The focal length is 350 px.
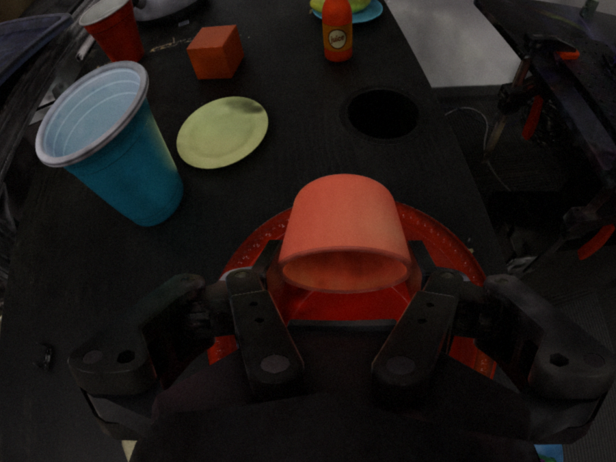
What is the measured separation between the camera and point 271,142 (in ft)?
1.08

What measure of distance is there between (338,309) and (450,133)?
7.93 inches

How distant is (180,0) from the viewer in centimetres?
44.8

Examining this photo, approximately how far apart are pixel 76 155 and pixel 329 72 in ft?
0.93

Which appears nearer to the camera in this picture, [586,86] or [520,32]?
[586,86]

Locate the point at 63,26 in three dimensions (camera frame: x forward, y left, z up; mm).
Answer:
(377, 375, 293)

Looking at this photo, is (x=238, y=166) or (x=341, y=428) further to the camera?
(x=238, y=166)

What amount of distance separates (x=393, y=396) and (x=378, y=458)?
0.04m

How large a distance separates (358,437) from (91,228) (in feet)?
1.18

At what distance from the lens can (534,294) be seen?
0.308 feet

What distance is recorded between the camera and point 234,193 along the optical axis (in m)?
0.31

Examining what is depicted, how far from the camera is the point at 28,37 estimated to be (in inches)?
14.69

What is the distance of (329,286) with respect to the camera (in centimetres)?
17.6

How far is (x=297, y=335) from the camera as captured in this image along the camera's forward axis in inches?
3.62

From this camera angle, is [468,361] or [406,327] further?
[468,361]

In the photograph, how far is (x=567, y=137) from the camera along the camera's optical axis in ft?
1.84

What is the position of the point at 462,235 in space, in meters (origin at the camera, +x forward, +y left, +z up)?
(0.266, -0.124, -0.004)
